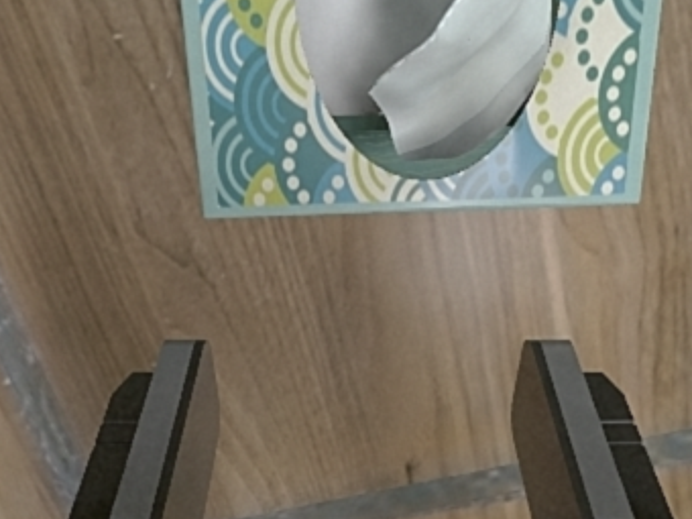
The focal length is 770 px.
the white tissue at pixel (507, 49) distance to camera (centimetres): 16.8
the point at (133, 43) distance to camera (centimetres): 30.9
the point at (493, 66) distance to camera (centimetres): 17.0
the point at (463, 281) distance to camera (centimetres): 33.8
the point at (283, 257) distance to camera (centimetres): 33.6
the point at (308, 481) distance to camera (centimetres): 37.1
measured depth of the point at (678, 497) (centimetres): 37.2
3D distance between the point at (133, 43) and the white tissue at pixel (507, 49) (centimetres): 18.8
